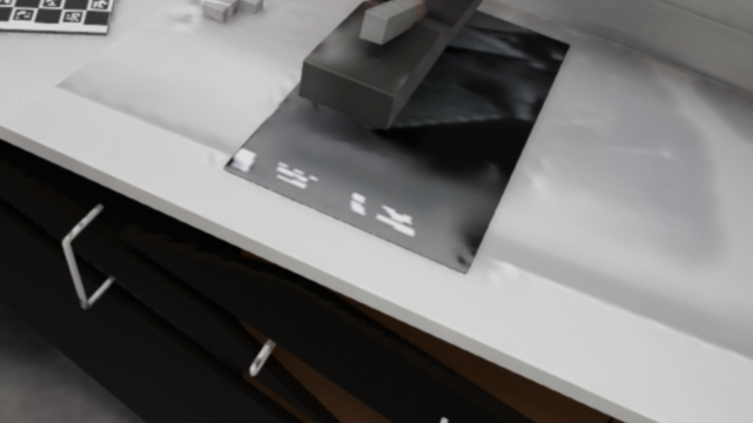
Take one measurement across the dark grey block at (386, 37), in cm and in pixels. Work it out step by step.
True span ≈ 12.4 cm
Opposite edges: (351, 11), (429, 69)
Apparent span = √((429 - 351)² + (69 - 11)²) = 97 px
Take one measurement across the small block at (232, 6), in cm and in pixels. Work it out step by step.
True span ≈ 8.3 cm
Opposite edges: (202, 4), (260, 9)
Apparent span = √((260 - 202)² + (9 - 4)²) = 58 px
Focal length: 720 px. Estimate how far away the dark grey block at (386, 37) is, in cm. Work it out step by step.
Distance from the camera = focal length × true span / apparent span = 720 × 12.4 / 97 = 92.0 cm
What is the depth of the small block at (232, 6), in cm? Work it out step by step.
Distance from the camera = focal length × true span / apparent span = 720 × 8.3 / 58 = 103.0 cm
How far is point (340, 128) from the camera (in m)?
0.931
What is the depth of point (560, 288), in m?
0.820
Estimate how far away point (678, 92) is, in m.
1.135
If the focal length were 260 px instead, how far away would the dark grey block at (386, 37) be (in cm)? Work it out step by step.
Distance from the camera = focal length × true span / apparent span = 260 × 12.4 / 97 = 33.2 cm
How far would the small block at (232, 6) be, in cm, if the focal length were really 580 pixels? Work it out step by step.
Distance from the camera = focal length × true span / apparent span = 580 × 8.3 / 58 = 83.0 cm
